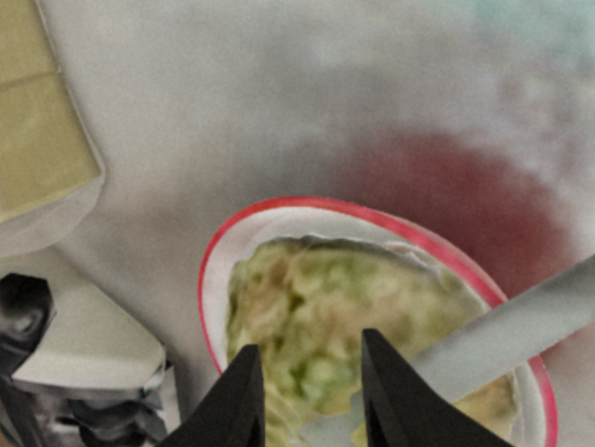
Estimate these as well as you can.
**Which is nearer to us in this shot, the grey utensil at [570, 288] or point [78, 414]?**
the grey utensil at [570, 288]

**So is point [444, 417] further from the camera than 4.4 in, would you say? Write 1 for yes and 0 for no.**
0

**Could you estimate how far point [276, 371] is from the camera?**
189 mm

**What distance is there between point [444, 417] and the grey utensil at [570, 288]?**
80 mm

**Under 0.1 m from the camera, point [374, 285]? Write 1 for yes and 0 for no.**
0

